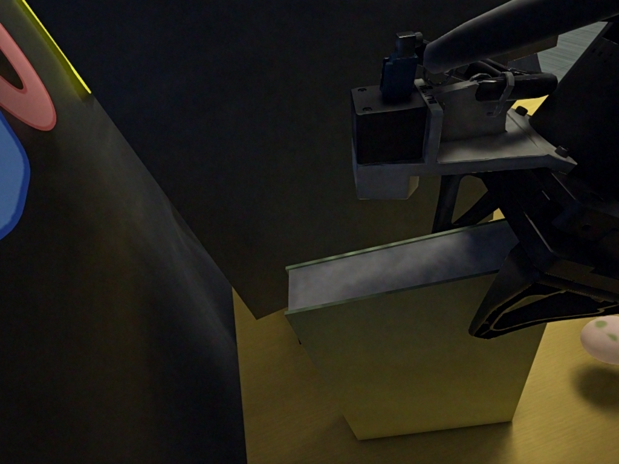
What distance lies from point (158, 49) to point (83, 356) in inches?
12.17

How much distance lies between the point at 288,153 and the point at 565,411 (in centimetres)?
39.0

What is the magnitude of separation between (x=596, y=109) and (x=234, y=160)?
22.9 centimetres

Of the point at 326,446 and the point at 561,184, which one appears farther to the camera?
the point at 326,446

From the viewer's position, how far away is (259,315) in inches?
16.22

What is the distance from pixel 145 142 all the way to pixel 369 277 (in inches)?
7.47

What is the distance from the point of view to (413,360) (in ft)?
0.881

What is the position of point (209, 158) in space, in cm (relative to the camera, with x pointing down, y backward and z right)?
(-5.9, -27.7, -8.0)

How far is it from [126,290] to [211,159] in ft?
1.141

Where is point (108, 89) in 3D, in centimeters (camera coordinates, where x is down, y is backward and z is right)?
(-9.5, -23.0, -13.4)

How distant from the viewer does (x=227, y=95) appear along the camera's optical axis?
0.827 feet

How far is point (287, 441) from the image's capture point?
1.377ft

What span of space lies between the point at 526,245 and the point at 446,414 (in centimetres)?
27.8

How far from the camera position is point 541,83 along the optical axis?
0.465ft

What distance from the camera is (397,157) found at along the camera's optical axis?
154 mm

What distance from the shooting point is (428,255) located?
223 millimetres

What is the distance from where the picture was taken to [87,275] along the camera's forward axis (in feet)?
1.431

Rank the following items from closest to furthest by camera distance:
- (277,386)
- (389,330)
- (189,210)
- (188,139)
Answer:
(389,330), (188,139), (189,210), (277,386)

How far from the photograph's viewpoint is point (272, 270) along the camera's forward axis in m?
0.373

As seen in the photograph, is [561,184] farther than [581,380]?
No

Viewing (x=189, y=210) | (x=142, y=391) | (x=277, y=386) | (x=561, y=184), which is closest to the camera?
(x=561, y=184)

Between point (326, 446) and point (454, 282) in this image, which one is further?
point (326, 446)

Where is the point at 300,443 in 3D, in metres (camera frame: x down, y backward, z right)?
(0.254, -0.414, -0.011)
